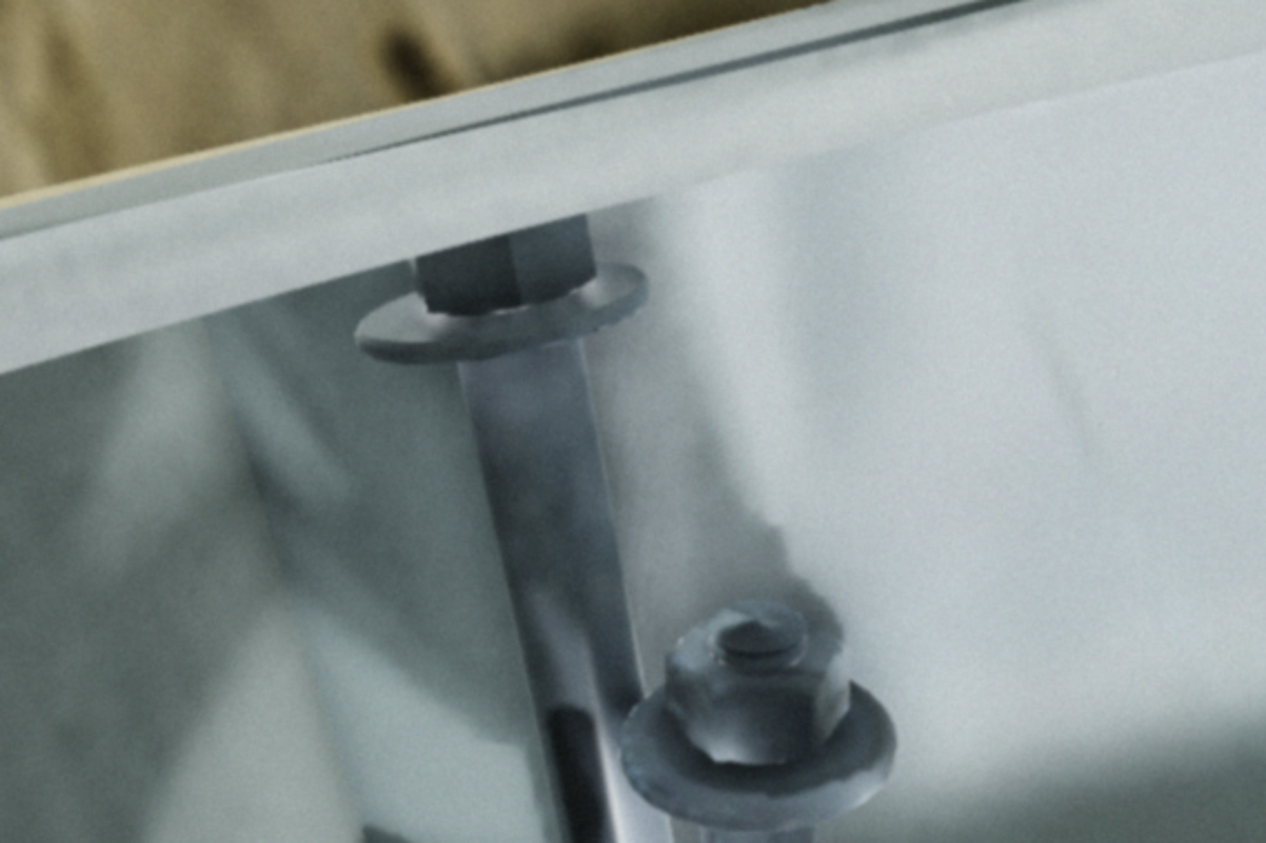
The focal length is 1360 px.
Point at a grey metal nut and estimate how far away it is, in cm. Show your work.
Pixel: (762, 735)
Opposite edges: (665, 687), (849, 692)
Apparent size = √((849 − 665)² + (692 − 687)²) = 184 px
True size ≈ 1.5 cm
Distance = focal length × true size ÷ apparent size = 1360 × 1.5 ÷ 184 = 11.1 cm
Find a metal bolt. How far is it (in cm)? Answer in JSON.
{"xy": [748, 628], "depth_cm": 10.5}
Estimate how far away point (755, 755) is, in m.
0.104
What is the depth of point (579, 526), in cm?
10.6
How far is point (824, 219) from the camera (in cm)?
10.6
